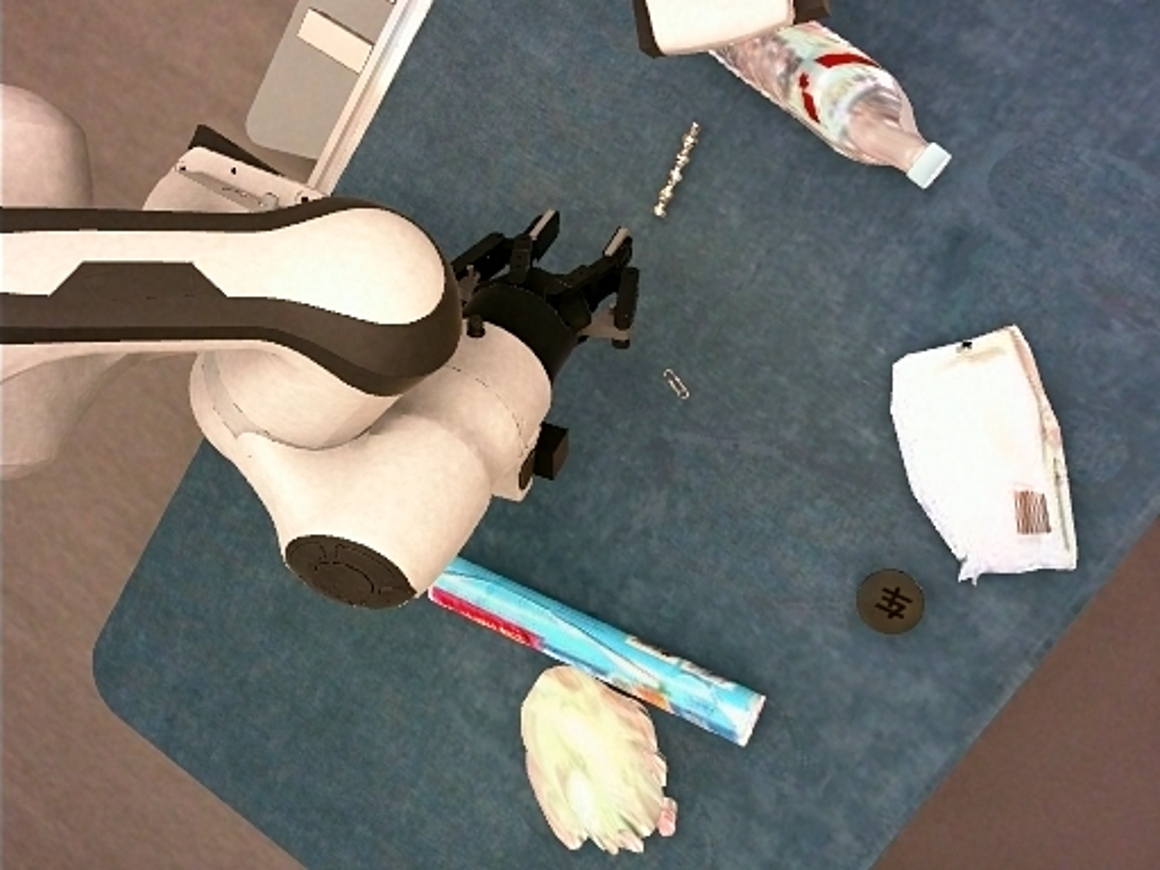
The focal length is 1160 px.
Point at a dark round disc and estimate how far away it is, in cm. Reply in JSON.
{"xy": [898, 599], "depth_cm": 92.7}
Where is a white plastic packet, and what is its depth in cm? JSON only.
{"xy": [973, 479], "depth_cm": 88.5}
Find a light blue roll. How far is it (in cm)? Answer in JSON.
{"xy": [526, 617], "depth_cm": 100.0}
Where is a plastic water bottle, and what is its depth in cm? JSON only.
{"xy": [859, 107], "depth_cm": 84.0}
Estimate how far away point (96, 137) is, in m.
2.013
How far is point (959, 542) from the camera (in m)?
0.906
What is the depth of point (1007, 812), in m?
1.666
